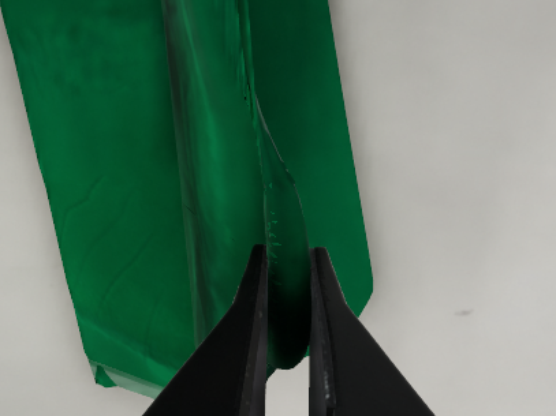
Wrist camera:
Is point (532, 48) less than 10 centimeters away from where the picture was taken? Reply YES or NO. NO
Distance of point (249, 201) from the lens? roughly 15.6 centimeters
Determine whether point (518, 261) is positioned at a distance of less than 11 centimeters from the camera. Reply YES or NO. NO
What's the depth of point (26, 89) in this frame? roughly 20.4 centimeters
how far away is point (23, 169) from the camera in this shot roughly 22.5 centimeters
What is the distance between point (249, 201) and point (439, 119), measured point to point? roughly 11.1 centimeters
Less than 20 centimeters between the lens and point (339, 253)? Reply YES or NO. NO
